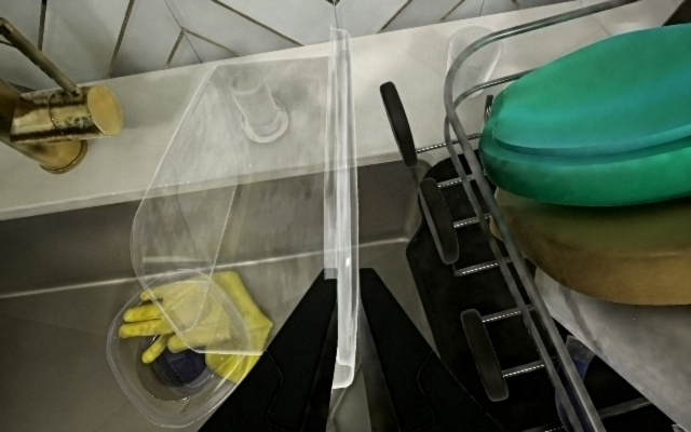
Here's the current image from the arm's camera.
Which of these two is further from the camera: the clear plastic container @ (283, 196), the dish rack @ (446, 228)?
The dish rack

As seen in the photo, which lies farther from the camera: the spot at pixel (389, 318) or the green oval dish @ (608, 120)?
The green oval dish @ (608, 120)

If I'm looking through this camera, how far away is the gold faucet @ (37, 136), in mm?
Roughly 315 millimetres

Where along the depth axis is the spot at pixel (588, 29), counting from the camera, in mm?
Roughly 370 millimetres

